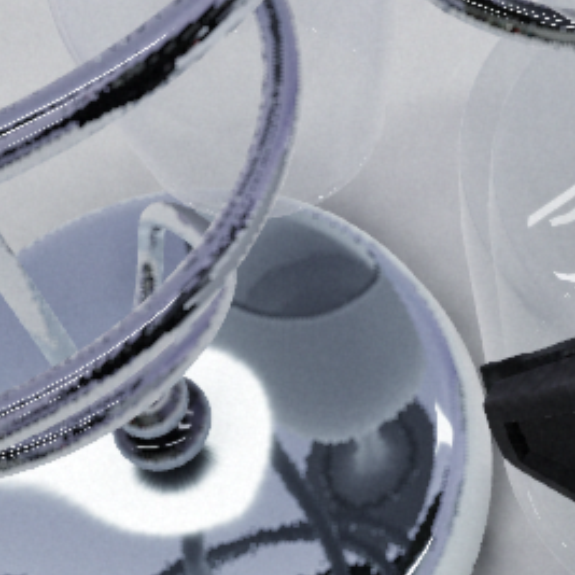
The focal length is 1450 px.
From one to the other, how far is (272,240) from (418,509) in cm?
8.1

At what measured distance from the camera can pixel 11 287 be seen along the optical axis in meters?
0.258

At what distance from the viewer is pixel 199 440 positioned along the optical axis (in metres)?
0.340

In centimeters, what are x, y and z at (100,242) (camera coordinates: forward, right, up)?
(38.2, -4.9, 1.2)

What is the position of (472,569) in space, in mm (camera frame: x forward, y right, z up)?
(343, 43, -65)

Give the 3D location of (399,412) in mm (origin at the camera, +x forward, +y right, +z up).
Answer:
(345, 26, -29)

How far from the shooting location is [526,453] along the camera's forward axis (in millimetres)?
176

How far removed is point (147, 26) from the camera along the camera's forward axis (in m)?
0.128

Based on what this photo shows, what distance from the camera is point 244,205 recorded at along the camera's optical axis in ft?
0.588

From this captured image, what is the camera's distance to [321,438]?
34.5cm

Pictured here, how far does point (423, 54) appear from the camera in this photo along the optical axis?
428 mm

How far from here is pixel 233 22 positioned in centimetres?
13.2

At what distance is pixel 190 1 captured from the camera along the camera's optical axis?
13.0 centimetres
